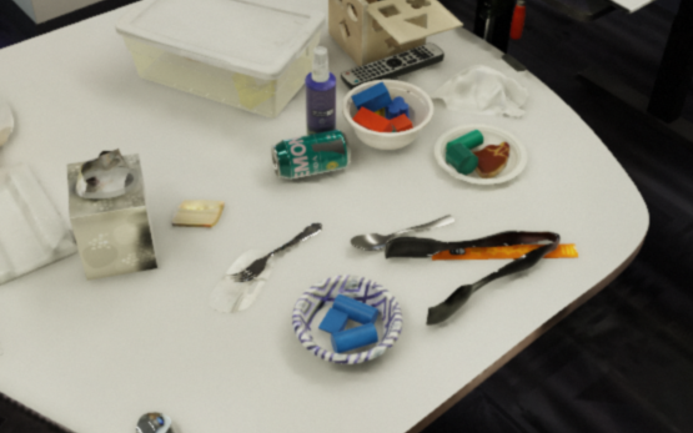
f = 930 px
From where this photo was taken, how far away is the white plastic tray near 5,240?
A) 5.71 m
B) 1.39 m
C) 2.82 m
B)

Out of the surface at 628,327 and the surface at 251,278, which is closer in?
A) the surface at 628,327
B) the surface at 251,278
B)

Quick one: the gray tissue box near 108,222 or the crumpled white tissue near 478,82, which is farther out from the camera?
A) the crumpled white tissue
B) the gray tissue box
A)

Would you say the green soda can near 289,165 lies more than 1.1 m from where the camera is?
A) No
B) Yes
B)

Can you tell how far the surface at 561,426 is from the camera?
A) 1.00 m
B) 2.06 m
B)

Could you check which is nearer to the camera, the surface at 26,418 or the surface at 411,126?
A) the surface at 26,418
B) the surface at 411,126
A)

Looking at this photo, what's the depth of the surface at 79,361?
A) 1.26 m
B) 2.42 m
A)

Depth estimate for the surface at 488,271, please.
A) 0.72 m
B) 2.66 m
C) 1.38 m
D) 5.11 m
C)

